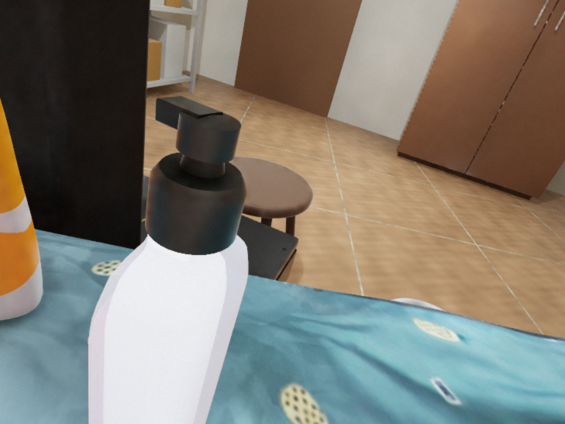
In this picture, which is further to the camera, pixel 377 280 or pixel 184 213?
pixel 377 280

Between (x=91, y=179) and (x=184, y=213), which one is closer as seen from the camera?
(x=184, y=213)

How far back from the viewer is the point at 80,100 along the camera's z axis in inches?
14.25

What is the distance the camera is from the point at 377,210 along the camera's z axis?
5.319 feet

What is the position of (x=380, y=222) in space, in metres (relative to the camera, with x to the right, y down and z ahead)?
(0.419, 0.047, 1.521)

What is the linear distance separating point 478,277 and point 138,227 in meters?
1.26

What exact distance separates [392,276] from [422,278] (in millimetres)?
116

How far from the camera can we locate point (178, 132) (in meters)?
0.10

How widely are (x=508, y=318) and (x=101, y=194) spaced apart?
4.108ft

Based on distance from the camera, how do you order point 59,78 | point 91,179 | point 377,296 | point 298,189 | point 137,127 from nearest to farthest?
point 59,78
point 91,179
point 137,127
point 298,189
point 377,296

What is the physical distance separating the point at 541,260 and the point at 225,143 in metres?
1.89

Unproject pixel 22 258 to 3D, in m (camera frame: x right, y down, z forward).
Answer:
(-0.176, 0.031, 0.239)

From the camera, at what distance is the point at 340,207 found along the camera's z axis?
1561mm

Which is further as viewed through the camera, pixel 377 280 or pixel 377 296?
pixel 377 280

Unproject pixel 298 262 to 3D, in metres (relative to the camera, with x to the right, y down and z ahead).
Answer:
(0.053, 0.164, 1.152)

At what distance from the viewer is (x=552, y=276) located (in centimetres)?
147.0

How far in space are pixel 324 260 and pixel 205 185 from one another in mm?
1115

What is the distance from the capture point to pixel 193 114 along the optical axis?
0.10 metres

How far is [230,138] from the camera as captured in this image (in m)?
0.10

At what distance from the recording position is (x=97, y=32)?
35.0 cm

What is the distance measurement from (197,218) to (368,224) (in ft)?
4.70

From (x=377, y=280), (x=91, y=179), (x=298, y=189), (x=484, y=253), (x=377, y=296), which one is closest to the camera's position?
(x=91, y=179)

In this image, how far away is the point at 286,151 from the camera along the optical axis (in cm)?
200.0
